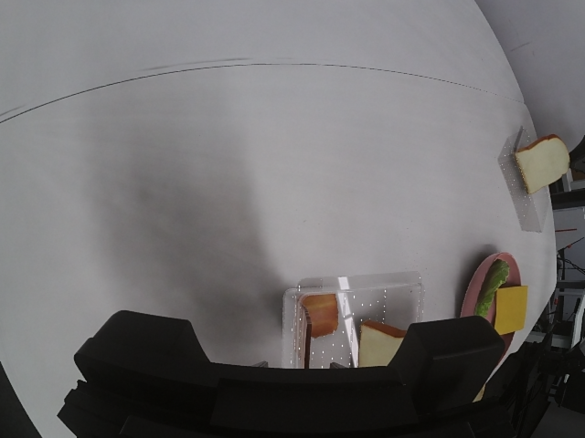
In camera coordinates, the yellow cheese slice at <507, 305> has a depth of thirty-six centimetres.
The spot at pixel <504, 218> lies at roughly forty-one centimetres from the camera.
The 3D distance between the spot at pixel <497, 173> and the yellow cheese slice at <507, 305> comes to twenty-five centimetres.
